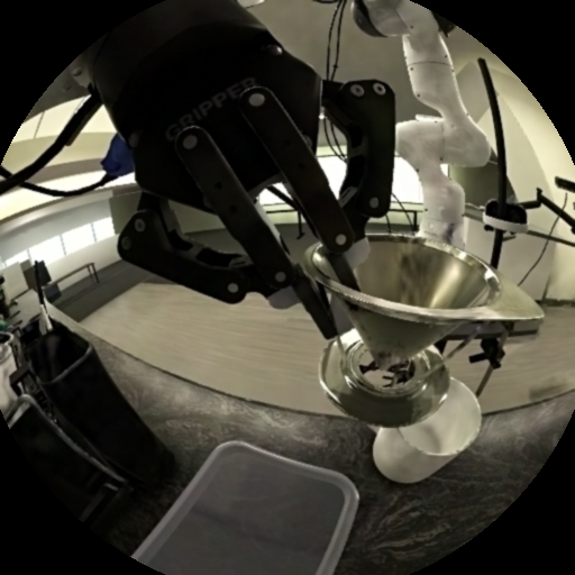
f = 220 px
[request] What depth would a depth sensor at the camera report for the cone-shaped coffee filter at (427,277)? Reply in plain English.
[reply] The cone-shaped coffee filter at (427,277) appears at a camera distance of 12.4 cm.
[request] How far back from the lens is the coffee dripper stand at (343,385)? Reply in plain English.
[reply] From the lens, the coffee dripper stand at (343,385) is about 12.6 cm away.
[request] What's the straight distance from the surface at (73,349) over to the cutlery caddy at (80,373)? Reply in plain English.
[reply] The 3D distance between the surface at (73,349) and the cutlery caddy at (80,373) comes to 9.4 cm.
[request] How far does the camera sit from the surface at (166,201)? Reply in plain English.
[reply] Along the camera's viewing axis, the surface at (166,201) is 7.8 cm out.
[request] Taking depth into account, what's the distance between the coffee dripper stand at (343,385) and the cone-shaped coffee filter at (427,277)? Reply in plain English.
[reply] distance from the coffee dripper stand at (343,385) to the cone-shaped coffee filter at (427,277) is roughly 9.1 cm
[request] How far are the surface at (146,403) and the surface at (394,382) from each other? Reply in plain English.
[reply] The segment joining the surface at (146,403) and the surface at (394,382) has a length of 47.7 cm.
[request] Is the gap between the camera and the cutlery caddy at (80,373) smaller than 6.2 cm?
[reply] no
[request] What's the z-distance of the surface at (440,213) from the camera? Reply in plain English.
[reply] The camera sees the surface at (440,213) at a depth of 37.6 cm.
